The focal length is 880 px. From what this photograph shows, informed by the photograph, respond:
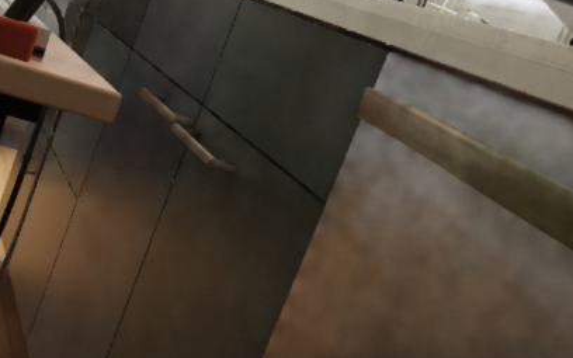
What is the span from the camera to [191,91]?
1256 millimetres

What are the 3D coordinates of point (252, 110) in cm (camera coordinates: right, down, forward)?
(-4.1, -8.2, 105.2)

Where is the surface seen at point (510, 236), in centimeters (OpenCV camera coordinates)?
(15.0, 3.9, 58.5)

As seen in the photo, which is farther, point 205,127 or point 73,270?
point 73,270

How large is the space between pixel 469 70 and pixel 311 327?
0.27 meters

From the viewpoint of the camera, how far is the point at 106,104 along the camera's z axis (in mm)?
804

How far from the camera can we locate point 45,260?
1.74 meters

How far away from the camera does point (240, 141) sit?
1.06 m

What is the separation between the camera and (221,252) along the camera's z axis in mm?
1019

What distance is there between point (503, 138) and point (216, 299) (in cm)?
47.1

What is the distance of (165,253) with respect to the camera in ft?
3.86

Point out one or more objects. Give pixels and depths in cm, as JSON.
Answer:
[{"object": "sink door", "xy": [143, 152], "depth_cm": 137.4}, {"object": "drawer", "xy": [113, 11], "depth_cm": 180.3}, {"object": "dish drying rack", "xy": [570, 2], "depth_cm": 70.2}]

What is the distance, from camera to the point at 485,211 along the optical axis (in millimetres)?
615

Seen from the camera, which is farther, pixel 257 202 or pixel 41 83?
pixel 257 202

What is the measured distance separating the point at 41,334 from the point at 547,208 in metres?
1.30

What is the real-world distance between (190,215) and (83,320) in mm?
387

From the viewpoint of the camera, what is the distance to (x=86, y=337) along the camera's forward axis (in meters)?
1.38

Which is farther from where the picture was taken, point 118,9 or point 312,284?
point 118,9
